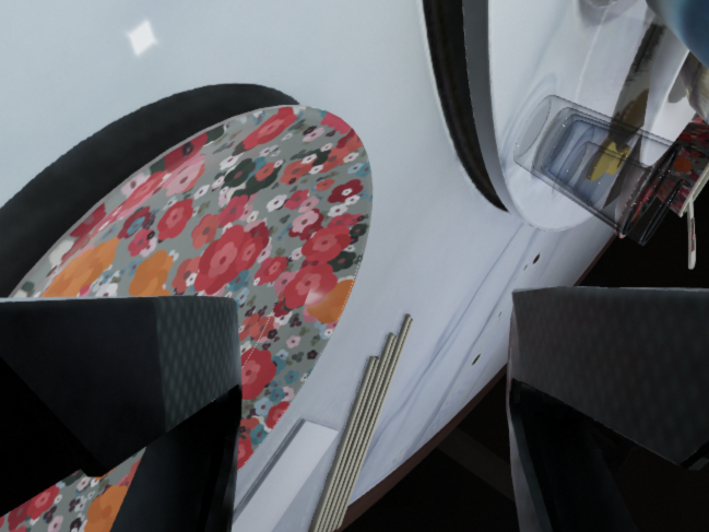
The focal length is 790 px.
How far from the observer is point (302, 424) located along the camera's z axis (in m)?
0.482

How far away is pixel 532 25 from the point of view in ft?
1.155

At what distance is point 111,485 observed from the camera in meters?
0.311

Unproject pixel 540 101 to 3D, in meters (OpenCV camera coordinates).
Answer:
(0.100, -0.089, 0.427)

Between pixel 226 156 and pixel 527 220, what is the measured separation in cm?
36.1

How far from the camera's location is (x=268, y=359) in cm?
36.2

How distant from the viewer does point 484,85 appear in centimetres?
35.1

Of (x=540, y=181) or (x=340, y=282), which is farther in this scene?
(x=540, y=181)

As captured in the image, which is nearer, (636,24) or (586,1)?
(586,1)

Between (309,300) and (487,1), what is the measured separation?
148 millimetres

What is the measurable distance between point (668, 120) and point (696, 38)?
39.2cm

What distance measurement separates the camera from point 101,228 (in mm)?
206

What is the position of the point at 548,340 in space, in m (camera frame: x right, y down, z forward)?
(0.016, 0.006, 0.063)

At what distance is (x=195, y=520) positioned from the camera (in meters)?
0.069

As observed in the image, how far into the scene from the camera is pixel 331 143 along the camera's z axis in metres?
0.280

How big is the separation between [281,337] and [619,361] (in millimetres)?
317

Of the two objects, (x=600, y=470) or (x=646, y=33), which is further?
(x=646, y=33)

